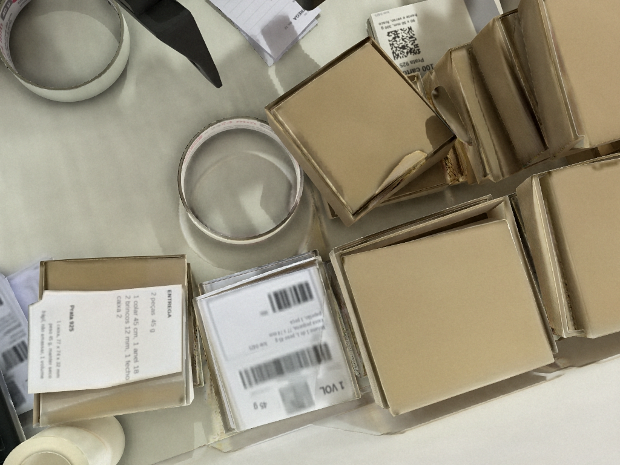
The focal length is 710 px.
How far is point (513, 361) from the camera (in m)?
0.311
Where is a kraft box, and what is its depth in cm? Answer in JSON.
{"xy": [358, 131], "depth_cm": 41.4}
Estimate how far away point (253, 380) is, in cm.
39.3
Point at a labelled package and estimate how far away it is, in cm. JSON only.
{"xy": [261, 350], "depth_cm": 39.3}
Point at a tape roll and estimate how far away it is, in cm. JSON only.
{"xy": [111, 73], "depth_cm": 45.7}
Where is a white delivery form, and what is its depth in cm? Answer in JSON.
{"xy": [133, 345], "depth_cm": 38.2}
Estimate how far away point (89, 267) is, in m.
0.385
